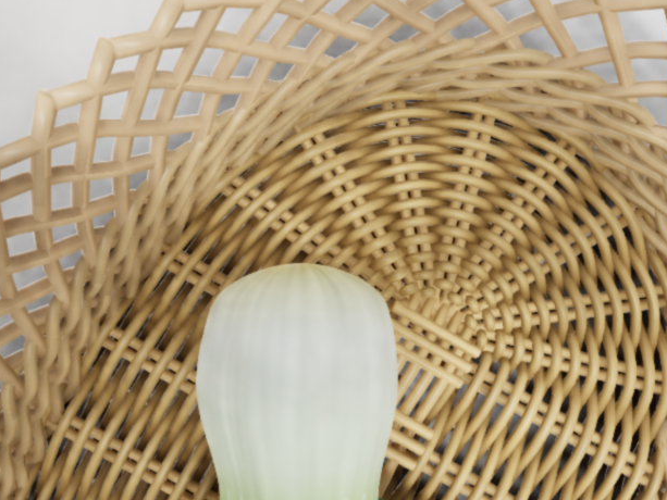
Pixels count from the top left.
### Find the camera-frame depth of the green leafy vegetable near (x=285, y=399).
12.1 centimetres.

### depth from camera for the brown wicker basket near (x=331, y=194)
17.4 centimetres.

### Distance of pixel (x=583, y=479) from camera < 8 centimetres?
No.

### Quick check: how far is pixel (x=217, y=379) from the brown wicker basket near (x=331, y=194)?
6.8 centimetres.

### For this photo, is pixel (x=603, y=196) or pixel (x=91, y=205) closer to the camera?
Pixel (x=91, y=205).

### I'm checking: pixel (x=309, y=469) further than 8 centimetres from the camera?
Yes.

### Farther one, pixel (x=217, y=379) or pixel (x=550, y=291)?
Pixel (x=550, y=291).

